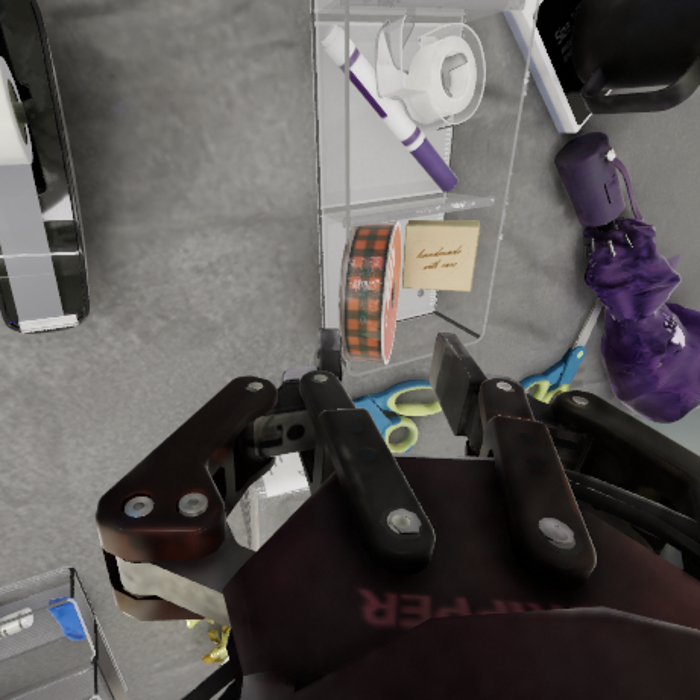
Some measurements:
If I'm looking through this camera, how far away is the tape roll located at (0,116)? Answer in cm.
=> 15.9
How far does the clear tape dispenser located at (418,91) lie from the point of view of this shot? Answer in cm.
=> 27.6
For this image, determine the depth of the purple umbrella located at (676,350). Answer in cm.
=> 51.8
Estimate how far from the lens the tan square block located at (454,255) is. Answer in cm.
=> 33.7
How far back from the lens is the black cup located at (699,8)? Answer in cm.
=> 26.7
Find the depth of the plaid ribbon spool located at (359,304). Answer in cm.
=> 26.1
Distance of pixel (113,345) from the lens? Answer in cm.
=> 27.8
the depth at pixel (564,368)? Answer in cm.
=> 53.6
